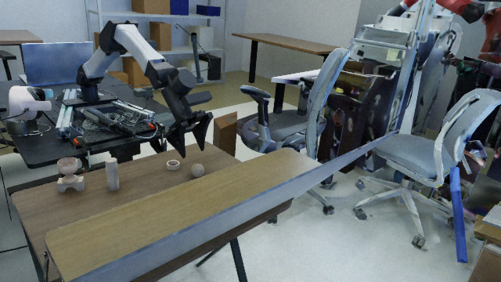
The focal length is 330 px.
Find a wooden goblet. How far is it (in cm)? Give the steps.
Position in the image: (68, 169)
Opposite edges: (66, 157), (71, 183)
Size in pixels = √((71 − 66)² + (183 − 157)²) = 26 px
Physical size ≈ 7.1 cm
Distance from the camera = focal length × physical size / size in pixels = 330 × 7.1 / 26 = 90.1 cm
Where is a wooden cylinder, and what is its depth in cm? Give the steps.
Position in the image: (112, 186)
Opposite edges: (110, 157), (114, 190)
Size in pixels = √((114 − 110)² + (190 − 157)²) = 33 px
Physical size ≈ 9.4 cm
Distance from the camera = focal length × physical size / size in pixels = 330 × 9.4 / 33 = 94.0 cm
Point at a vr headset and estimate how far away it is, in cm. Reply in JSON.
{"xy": [22, 95], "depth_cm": 104.9}
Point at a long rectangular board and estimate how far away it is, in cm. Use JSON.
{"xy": [123, 264], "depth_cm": 38.2}
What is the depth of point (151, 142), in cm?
128.6
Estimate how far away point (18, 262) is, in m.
1.529
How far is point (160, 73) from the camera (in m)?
0.946
